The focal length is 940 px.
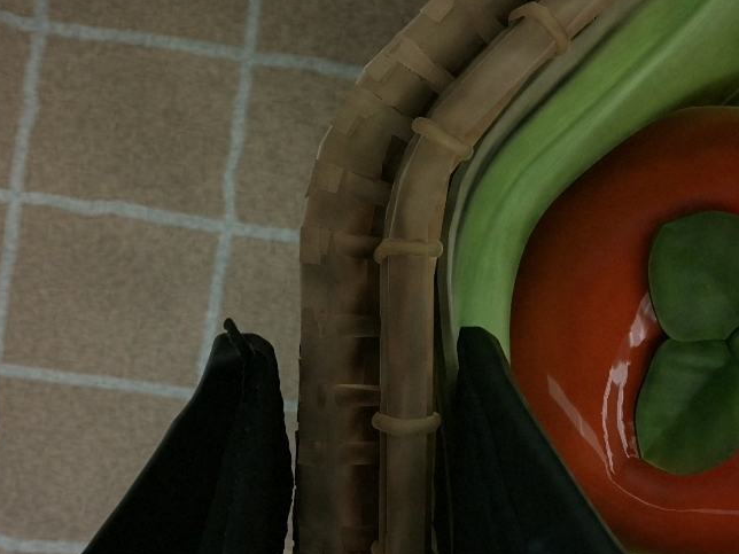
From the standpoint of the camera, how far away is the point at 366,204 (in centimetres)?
9.4

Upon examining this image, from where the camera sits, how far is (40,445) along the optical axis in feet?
0.702

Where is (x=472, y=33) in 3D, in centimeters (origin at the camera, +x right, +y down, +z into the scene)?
(1.0, -2.4, 9.2)

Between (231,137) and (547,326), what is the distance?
0.317 feet

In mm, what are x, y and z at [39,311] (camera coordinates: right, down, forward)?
(-74, 8, 212)

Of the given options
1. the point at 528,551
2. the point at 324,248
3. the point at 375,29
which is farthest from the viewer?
the point at 375,29

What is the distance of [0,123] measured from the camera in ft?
0.692

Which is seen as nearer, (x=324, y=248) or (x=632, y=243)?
(x=324, y=248)

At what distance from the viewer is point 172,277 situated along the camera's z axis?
0.697ft

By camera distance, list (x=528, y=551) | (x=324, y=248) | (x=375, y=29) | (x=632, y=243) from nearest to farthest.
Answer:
(x=528, y=551) → (x=324, y=248) → (x=632, y=243) → (x=375, y=29)

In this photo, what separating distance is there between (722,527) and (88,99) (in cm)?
15.6

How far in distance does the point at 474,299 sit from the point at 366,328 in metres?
0.021

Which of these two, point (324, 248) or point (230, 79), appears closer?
point (324, 248)

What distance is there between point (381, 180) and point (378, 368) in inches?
0.74

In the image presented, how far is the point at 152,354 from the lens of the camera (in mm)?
213

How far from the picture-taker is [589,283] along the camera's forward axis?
144 millimetres

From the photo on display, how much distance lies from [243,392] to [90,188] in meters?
0.135

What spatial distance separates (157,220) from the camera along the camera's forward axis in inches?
8.34

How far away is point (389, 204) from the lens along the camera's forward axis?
9.2 centimetres

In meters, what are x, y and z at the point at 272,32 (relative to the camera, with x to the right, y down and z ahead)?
(-0.022, -0.055, 0.210)

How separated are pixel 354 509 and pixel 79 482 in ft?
0.446

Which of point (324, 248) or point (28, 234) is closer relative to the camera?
point (324, 248)

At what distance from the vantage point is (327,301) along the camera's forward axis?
0.307ft
